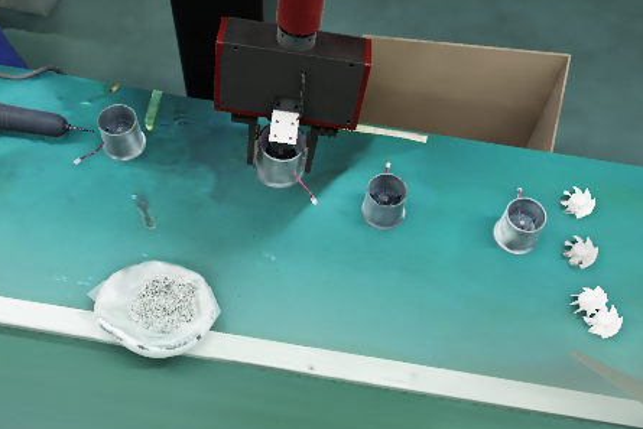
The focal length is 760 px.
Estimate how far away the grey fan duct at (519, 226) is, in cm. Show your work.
Physical size ≈ 7.7 cm
Edges: (504, 251), (537, 201)
Size in the image = √((537 − 504)² + (251 − 201)²) = 60 px
Depth = focal length × physical size ÷ size in the image = 760 × 7.7 ÷ 60 = 97.5 cm
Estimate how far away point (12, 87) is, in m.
1.109
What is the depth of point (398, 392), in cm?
92.9
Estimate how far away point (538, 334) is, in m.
0.962
